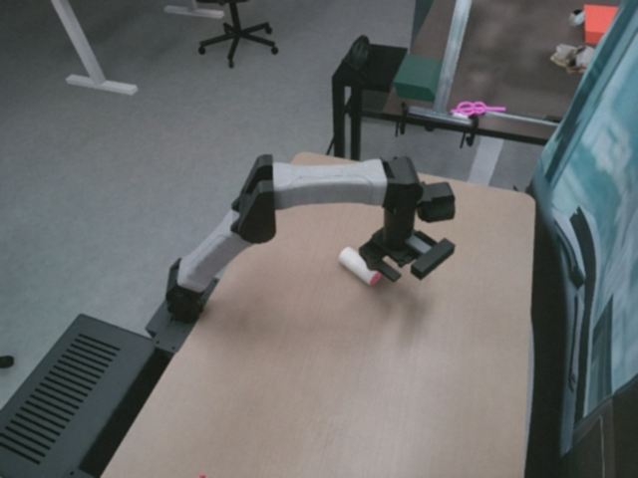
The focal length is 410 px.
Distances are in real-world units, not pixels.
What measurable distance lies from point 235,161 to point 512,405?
2.007 m

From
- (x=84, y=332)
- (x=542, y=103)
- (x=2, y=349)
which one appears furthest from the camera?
(x=2, y=349)

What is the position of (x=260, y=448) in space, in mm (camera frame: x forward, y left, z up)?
(743, 105, -379)

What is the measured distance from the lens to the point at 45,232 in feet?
7.003

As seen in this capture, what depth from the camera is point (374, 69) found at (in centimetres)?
160.7

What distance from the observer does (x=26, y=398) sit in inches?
40.50

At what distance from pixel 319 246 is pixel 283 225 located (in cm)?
12.0

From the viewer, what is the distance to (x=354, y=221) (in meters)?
1.080

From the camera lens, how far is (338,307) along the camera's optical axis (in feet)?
3.018

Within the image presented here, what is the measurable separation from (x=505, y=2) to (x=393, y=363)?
184.1 cm

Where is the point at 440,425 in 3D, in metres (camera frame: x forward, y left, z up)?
(0.752, -0.221, -0.341)

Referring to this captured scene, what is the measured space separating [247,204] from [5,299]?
1.824 meters

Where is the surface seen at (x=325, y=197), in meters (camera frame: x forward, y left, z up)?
(0.672, -0.011, 0.067)

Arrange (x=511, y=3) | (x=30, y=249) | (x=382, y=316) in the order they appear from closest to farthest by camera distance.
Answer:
(x=382, y=316) < (x=511, y=3) < (x=30, y=249)

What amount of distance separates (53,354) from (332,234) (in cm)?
81.3

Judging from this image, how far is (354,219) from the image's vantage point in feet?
3.558

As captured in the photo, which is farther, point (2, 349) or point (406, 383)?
point (2, 349)

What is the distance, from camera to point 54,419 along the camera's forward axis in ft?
3.256

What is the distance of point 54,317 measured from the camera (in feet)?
5.925

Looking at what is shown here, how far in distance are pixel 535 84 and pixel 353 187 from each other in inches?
45.38

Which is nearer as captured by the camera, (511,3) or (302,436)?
(302,436)

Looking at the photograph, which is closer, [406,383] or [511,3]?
[406,383]

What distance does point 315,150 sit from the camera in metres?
2.443
